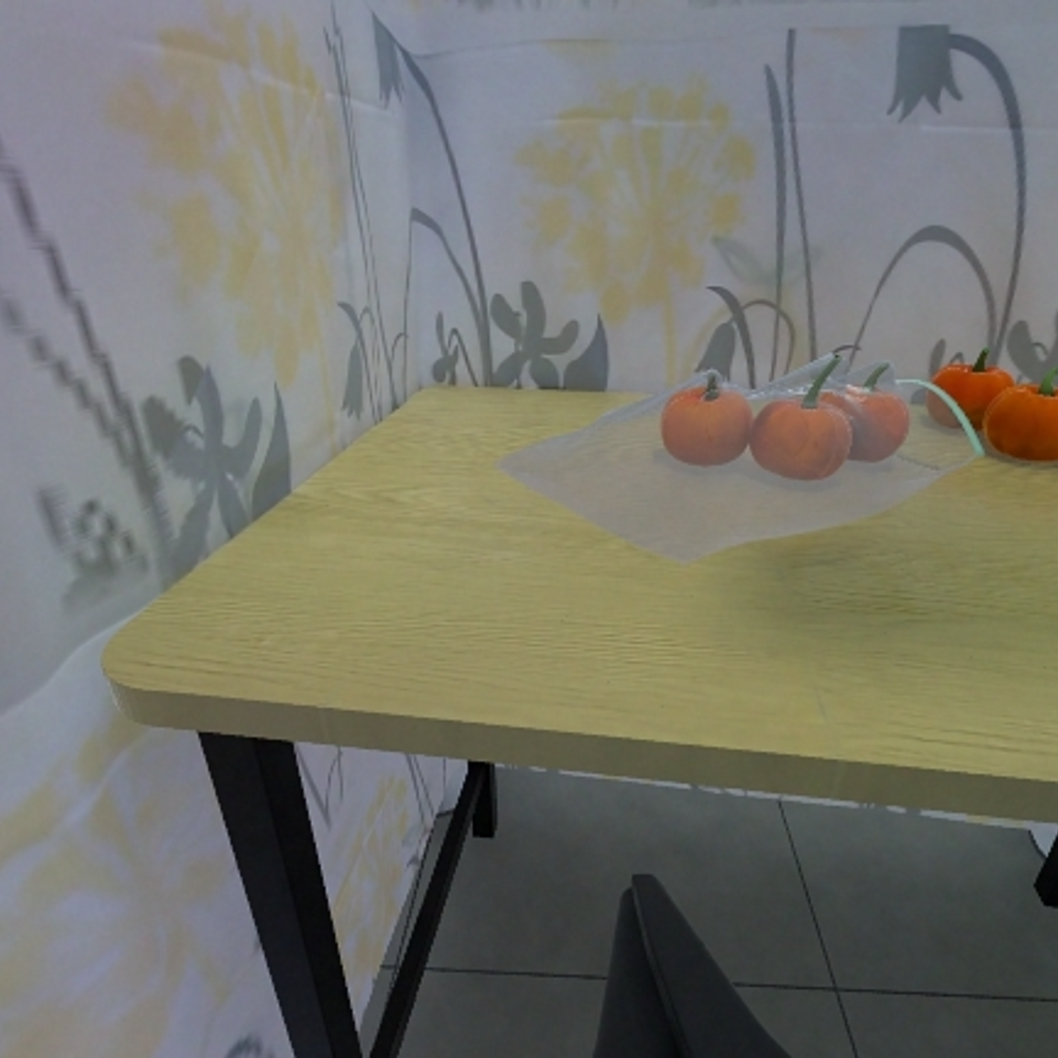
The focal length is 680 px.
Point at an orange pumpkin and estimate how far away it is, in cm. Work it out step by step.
Pixel: (1034, 424)
Endpoints: (1020, 384), (1057, 460)
Apparent size = sqrt((1057 - 1020)**2 + (460 - 384)**2) = 85 px
Physical size ~ 7.8 cm
Distance from the camera = focal length * physical size / apparent size = 680 * 7.8 / 85 = 62.4 cm
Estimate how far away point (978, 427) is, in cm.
69.5
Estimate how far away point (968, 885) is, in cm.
105.7
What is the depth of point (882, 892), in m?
1.04
